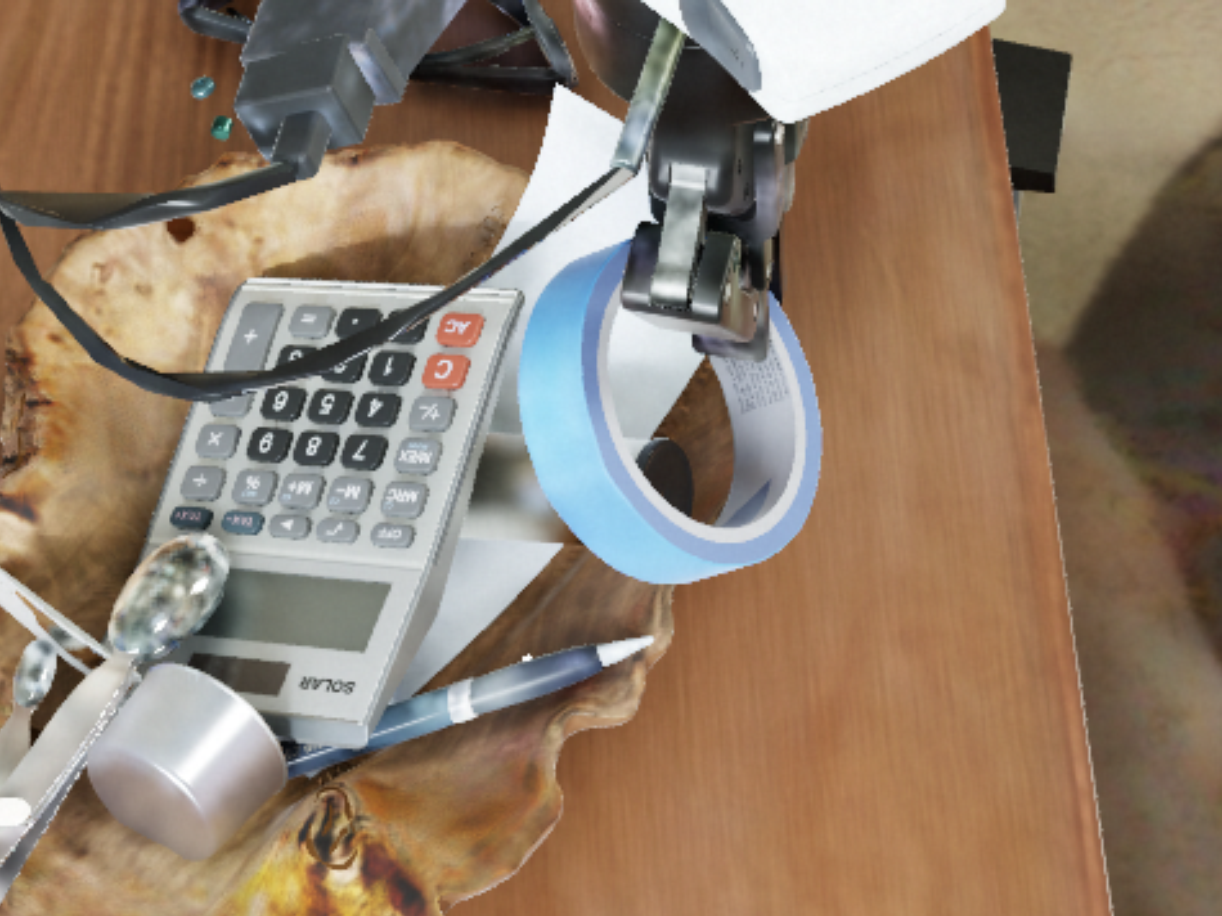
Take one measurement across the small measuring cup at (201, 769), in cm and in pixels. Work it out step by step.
Physical size ≈ 4.8 cm
Edge pixels: (113, 718), (262, 805)
Apparent size = √((262 − 113)² + (805 − 718)²) = 173 px
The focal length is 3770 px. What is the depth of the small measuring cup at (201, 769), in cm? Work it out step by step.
Depth = focal length × physical size / apparent size = 3770 × 4.8 / 173 = 104.6 cm
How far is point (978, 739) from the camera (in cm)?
109.7
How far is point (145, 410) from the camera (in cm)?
114.8
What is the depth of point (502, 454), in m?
1.097
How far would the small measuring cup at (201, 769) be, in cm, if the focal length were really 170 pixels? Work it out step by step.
Depth = focal length × physical size / apparent size = 170 × 4.8 / 173 = 4.7 cm
